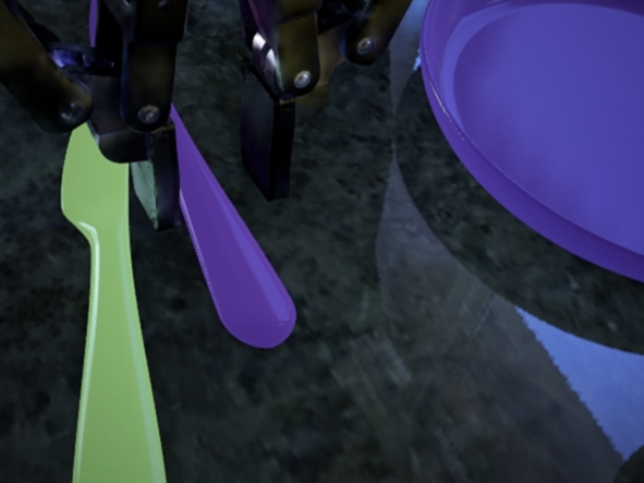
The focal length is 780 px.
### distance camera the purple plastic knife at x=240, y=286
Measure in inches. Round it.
Roughly 9 inches from the viewpoint.

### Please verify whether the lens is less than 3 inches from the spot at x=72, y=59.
no

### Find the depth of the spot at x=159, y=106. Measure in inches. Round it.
About 8 inches from the camera.

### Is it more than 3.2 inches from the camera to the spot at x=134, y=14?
yes

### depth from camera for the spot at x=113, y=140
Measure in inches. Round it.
Its depth is about 8 inches.

